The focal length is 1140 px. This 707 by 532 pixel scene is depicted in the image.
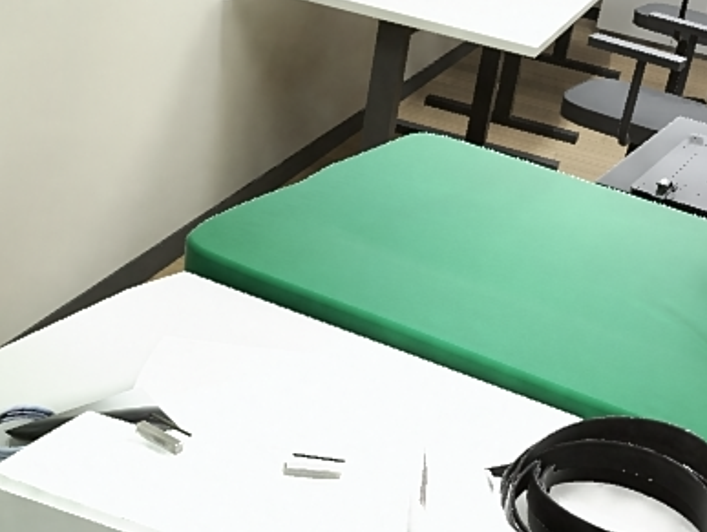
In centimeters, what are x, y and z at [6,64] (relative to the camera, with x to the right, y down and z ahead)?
(-61.4, -35.7, 213.2)

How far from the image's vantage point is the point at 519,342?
1.269 meters

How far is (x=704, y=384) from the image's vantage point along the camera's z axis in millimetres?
1239

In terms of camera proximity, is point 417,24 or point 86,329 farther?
point 417,24

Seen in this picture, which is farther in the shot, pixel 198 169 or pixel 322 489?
pixel 198 169

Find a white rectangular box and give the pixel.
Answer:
[158, 509]

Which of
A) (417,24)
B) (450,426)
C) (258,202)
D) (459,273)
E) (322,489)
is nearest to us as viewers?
(322,489)

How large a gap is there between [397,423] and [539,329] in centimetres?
27.0

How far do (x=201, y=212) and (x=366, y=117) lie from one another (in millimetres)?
530

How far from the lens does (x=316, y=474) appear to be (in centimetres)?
95.0

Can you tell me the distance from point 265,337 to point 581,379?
345 millimetres

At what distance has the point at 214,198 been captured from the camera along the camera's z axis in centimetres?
317.9

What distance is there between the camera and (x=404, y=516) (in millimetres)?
905

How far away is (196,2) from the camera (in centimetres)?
276.7

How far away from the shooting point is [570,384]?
46.95 inches

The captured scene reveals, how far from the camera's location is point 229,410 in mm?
1099

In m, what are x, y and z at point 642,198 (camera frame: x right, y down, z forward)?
(0.480, -0.113, 1.865)

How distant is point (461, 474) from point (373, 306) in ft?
1.035
